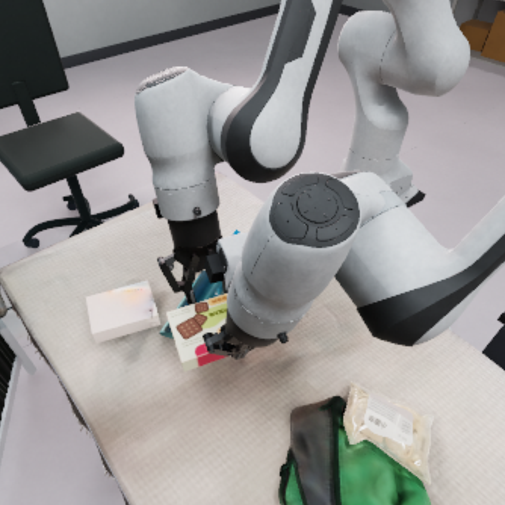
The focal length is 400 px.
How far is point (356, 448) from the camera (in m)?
0.594
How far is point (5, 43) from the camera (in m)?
1.594
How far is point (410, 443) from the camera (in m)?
0.571
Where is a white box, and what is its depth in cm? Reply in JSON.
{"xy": [112, 321], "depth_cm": 73.5}
